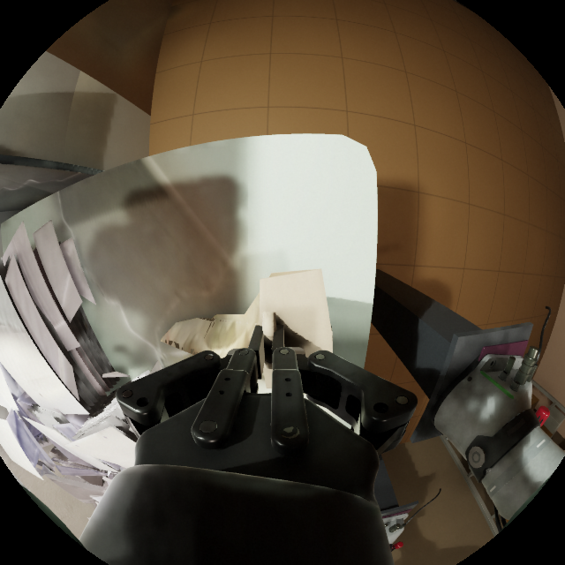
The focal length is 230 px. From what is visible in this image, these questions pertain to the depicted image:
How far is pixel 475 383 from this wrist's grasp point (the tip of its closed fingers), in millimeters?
317

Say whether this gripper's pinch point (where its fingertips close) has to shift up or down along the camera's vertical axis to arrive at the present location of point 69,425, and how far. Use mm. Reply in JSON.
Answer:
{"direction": "down", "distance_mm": 173}

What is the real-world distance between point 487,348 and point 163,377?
0.40 meters

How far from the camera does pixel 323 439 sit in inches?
2.43

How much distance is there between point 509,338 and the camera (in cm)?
24.3

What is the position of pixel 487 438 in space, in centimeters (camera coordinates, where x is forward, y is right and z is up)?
(15.5, 26.1, -19.8)

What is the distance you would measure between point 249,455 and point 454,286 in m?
1.31

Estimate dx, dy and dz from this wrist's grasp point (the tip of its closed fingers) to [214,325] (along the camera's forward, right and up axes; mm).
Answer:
(59, -60, -3)

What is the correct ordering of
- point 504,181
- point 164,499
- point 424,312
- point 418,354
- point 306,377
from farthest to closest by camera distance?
point 504,181 → point 424,312 → point 418,354 → point 306,377 → point 164,499

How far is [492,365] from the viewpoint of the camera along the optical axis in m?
0.23

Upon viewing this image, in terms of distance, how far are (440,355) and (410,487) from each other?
146.1cm

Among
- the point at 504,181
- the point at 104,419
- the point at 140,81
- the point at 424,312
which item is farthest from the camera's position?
the point at 504,181

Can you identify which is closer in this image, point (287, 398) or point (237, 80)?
point (287, 398)

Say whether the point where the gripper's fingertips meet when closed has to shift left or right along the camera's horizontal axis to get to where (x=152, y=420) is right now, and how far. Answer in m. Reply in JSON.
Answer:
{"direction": "left", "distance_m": 0.043}

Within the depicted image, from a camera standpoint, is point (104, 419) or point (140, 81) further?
point (140, 81)

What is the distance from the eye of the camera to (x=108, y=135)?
544 mm

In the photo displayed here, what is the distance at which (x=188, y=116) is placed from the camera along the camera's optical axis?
31.52 inches

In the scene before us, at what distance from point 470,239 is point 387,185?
1.916 feet

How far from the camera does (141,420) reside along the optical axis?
6.7 centimetres

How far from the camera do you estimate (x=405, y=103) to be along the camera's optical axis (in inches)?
29.81

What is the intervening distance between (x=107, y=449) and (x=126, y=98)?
1157mm

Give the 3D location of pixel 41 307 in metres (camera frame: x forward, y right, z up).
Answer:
(0.175, -0.310, -0.032)

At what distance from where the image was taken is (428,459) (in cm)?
108.7

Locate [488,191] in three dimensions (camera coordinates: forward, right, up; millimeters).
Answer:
(840, 1163, 516)

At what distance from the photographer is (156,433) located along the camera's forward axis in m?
0.06

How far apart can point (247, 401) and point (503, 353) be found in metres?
0.42

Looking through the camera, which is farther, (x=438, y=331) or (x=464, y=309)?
(x=464, y=309)
